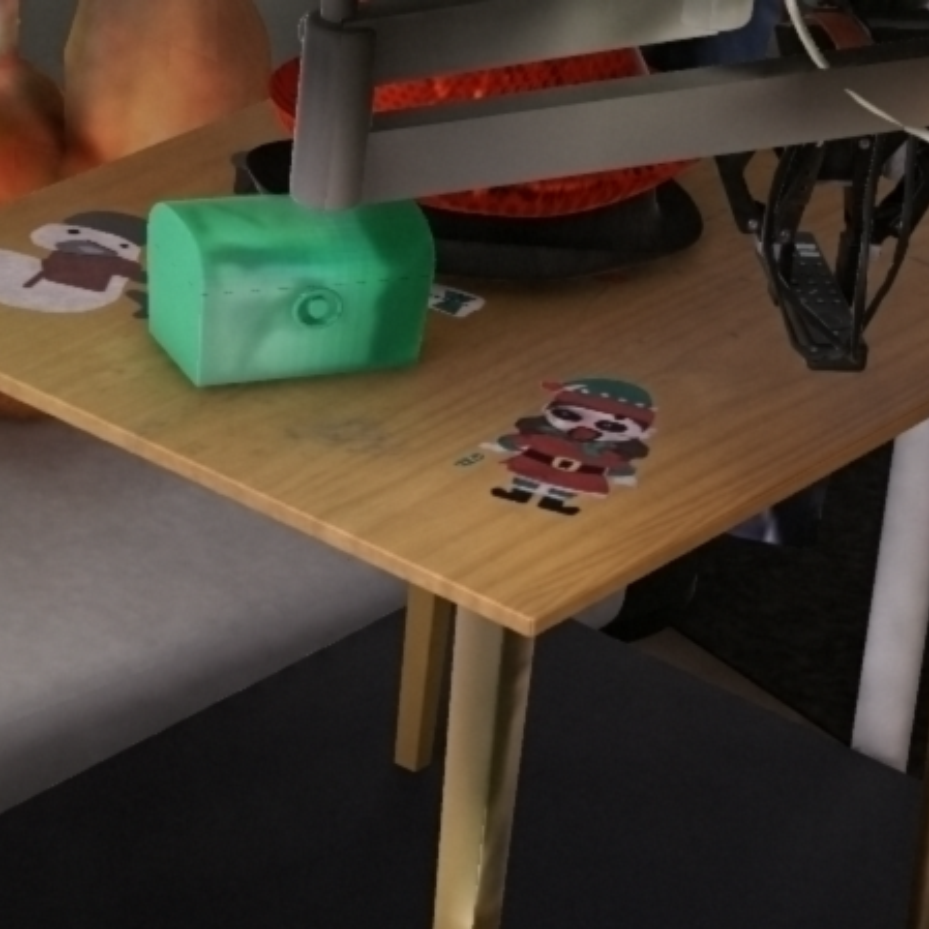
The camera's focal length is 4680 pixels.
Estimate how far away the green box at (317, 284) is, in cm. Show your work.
True size: about 15.2 cm
Opposite edges: (149, 295), (432, 278)
Size in pixels = sqrt((432 - 149)^2 + (295 - 278)^2) = 284 px
Distance from the camera = focal length * true size / size in pixels = 4680 * 15.2 / 284 = 250.5 cm
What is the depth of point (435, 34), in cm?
169.7
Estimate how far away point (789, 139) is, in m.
1.76
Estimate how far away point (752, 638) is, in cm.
423.8
